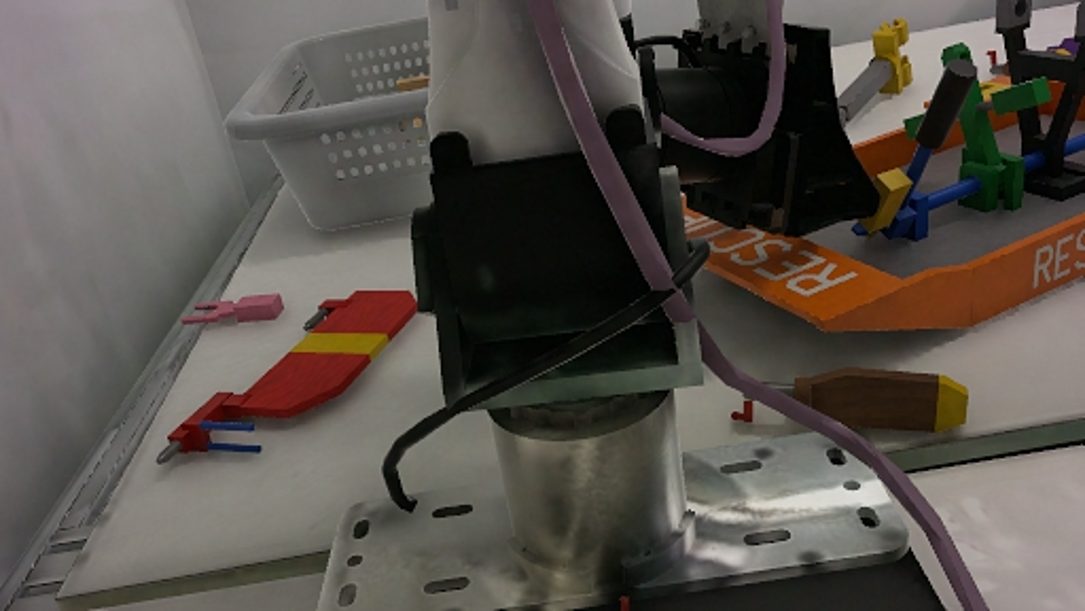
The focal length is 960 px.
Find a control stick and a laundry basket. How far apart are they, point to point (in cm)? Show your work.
Control stick: at (956, 83), depth ≈ 48.9 cm
Laundry basket: at (357, 179), depth ≈ 74.8 cm
Gap across the image ≈ 35.7 cm
Depth gap = 74.8 - 48.9 = 25.9 cm
Straight-line distance = √(gap across the image² + depth gap²) = √(35.7² + 25.9²) = 44.1 cm
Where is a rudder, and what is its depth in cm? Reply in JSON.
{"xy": [354, 323], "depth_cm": 59.9}
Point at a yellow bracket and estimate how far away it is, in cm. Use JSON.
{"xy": [872, 81], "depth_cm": 82.2}
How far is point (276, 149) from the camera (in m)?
0.73
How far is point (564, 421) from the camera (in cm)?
29.6
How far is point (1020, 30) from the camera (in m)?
0.60
